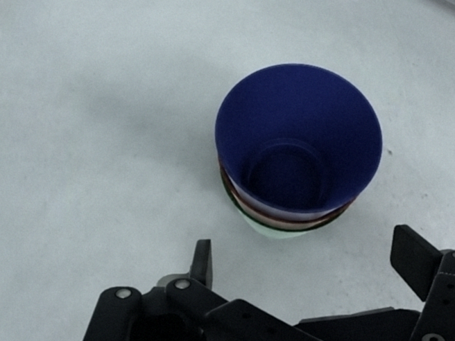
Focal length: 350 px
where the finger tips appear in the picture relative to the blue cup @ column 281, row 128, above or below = below
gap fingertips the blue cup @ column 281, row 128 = 7.5 cm
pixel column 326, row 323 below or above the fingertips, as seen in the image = below
